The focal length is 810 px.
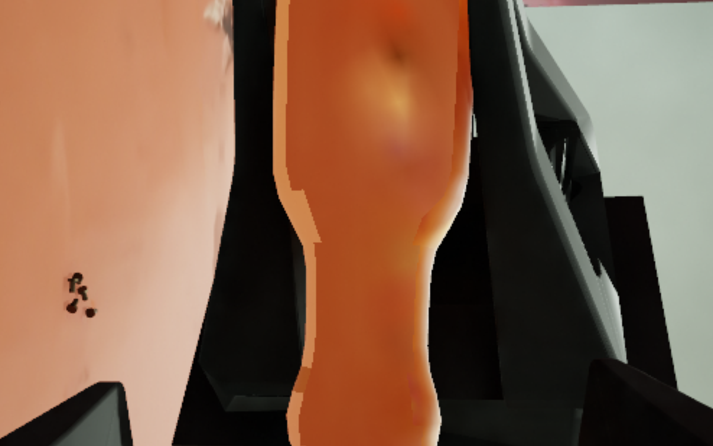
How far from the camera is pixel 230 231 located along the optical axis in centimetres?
13.0

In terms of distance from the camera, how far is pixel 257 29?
0.370 ft

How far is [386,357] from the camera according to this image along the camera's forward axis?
0.10 meters

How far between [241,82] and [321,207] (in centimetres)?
2.5

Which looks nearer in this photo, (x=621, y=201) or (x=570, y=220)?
(x=570, y=220)

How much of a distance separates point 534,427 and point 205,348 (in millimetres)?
61

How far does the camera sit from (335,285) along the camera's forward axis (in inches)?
4.14

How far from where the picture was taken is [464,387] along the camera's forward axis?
0.469ft

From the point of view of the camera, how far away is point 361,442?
0.10m

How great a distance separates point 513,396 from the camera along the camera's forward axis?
134mm

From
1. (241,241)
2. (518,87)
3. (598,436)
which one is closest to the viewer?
(598,436)

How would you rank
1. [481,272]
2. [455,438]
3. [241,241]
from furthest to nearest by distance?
1. [481,272]
2. [455,438]
3. [241,241]

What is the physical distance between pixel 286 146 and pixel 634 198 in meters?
0.11

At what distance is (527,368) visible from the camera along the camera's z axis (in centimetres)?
13.1

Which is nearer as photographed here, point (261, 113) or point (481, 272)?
point (261, 113)

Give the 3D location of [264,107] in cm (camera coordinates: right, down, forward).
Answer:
(-1.3, -1.7, 11.8)

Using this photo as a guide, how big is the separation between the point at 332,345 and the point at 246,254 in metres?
0.03

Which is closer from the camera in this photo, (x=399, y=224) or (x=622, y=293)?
(x=399, y=224)

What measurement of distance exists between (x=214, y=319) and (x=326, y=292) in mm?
39

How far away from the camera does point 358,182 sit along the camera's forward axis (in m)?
0.10

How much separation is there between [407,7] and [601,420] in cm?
5.5

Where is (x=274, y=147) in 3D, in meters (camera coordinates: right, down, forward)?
(-0.011, -0.010, 0.110)

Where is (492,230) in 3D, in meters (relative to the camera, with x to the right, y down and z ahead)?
(0.020, 0.001, 0.119)
